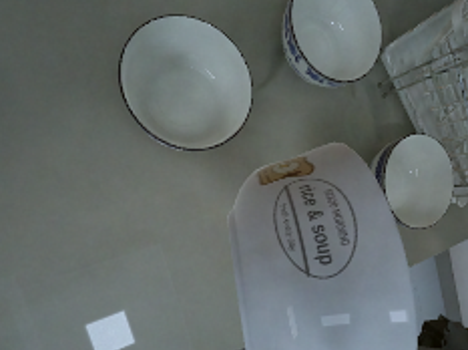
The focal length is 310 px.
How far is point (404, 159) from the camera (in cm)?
55.1
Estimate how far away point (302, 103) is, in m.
0.485
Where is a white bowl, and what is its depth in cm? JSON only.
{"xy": [308, 324], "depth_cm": 11.6}
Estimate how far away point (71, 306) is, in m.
0.377
